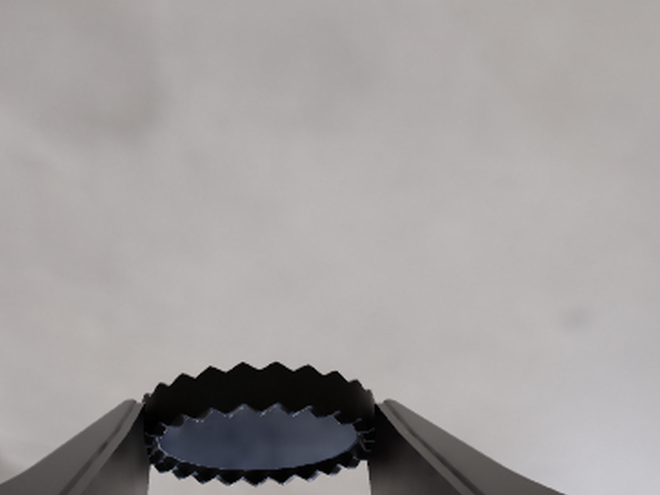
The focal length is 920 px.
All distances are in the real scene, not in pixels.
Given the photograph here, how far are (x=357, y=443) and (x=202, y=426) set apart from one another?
0.021 meters

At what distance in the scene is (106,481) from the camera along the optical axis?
8.5 centimetres

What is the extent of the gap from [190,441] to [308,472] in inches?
0.78

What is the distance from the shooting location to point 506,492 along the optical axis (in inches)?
2.99

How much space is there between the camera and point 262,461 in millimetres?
128

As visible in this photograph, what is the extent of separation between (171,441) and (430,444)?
0.134 feet

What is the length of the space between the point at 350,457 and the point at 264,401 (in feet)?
0.081

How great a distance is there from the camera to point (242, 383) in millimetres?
107

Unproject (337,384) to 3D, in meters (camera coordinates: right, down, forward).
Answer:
(0.001, 0.017, 0.112)

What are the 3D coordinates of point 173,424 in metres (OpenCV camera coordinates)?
(-0.019, 0.021, 0.109)

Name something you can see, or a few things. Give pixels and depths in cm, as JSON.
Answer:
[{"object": "black circular disc", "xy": [253, 426], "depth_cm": 11.6}]

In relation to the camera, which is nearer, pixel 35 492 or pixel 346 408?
pixel 35 492

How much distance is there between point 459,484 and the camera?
0.261 feet

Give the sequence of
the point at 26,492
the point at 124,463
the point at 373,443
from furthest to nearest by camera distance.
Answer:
the point at 373,443
the point at 124,463
the point at 26,492

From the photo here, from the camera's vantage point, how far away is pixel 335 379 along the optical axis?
0.367 feet

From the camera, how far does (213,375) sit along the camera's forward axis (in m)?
0.108

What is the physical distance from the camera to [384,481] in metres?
0.110

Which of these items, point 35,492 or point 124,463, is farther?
point 124,463
